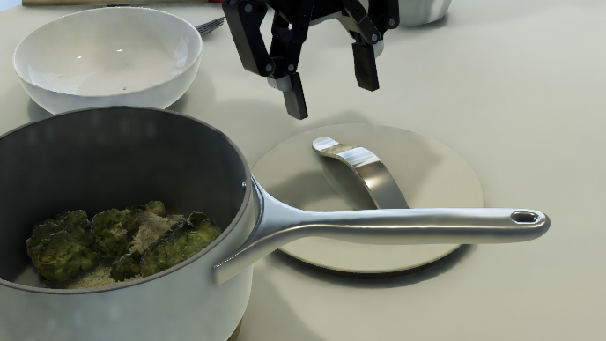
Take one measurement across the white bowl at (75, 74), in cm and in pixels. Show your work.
Physical span ≈ 17.9 cm
Opposite edges: (12, 64), (201, 54)
Span in the image = sqrt((201 - 12)^2 + (64 - 54)^2) = 189 px
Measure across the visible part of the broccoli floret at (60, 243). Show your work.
Physical span ≈ 5.0 cm
Opposite edges: (53, 218), (70, 279)
Span in the image = sqrt((70 - 53)^2 + (279 - 218)^2) = 63 px
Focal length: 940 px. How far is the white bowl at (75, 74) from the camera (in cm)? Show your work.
Distance from the camera = focal length * physical span / span in the image = 940 * 17.9 / 189 = 89.0 cm
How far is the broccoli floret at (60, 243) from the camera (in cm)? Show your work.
Distance from the camera = focal length * physical span / span in the image = 940 * 5.0 / 63 = 74.6 cm
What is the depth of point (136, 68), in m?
0.963
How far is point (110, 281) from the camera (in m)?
0.678
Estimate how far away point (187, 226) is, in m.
0.679
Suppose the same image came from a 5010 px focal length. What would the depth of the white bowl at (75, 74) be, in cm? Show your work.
Distance from the camera = focal length * physical span / span in the image = 5010 * 17.9 / 189 = 474.5 cm
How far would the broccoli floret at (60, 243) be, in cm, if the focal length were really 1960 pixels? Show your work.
Distance from the camera = focal length * physical span / span in the image = 1960 * 5.0 / 63 = 155.6 cm
